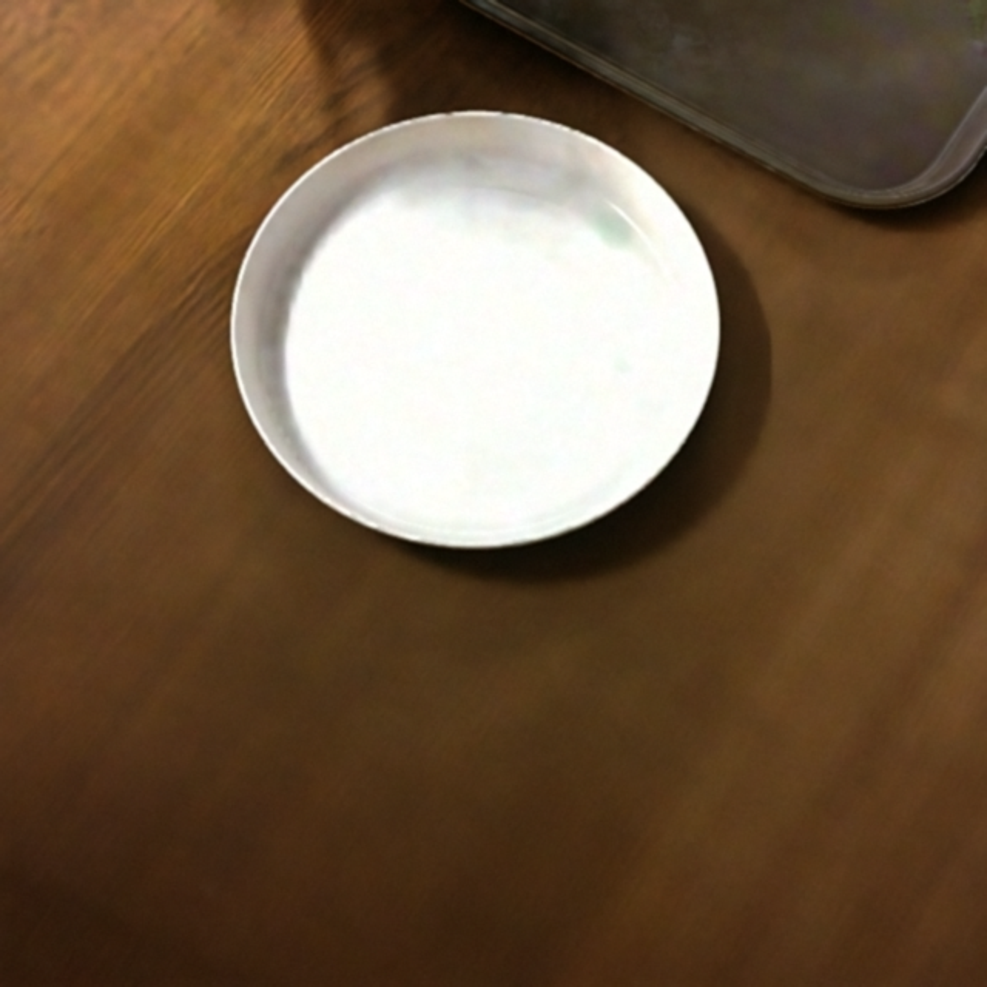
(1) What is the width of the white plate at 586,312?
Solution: 0.186 m
